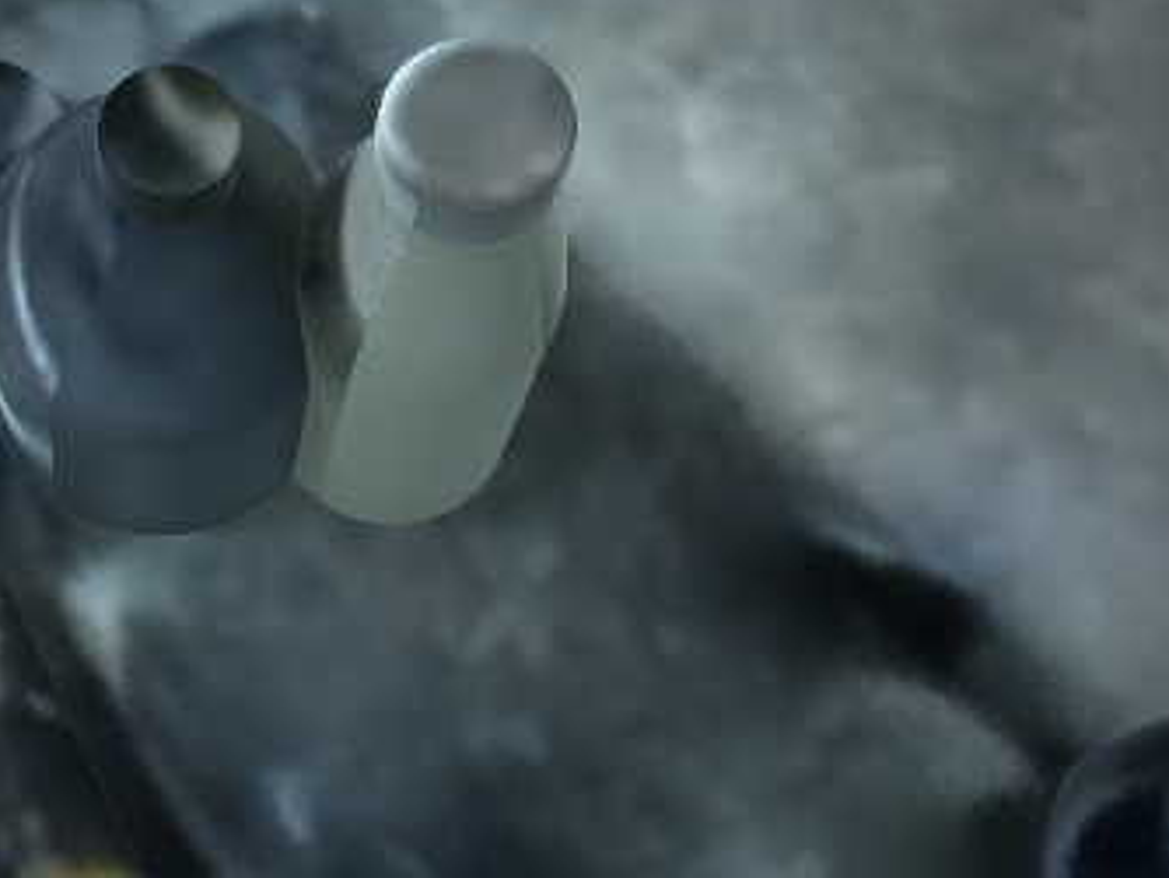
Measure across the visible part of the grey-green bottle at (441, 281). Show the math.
Actual span ~ 4.5 cm
Opposite edges: (298, 271), (563, 290)
Span in the image = sqrt((563 - 298)**2 + (290 - 271)**2) = 266 px
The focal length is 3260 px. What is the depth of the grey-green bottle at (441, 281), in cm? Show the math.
Distance = focal length * actual span / span in the image = 3260 * 4.5 / 266 = 55.2 cm
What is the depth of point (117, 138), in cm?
52.2
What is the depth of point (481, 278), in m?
0.527
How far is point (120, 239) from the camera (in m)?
0.546
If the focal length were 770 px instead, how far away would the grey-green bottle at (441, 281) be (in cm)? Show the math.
Distance = focal length * actual span / span in the image = 770 * 4.5 / 266 = 13.0 cm
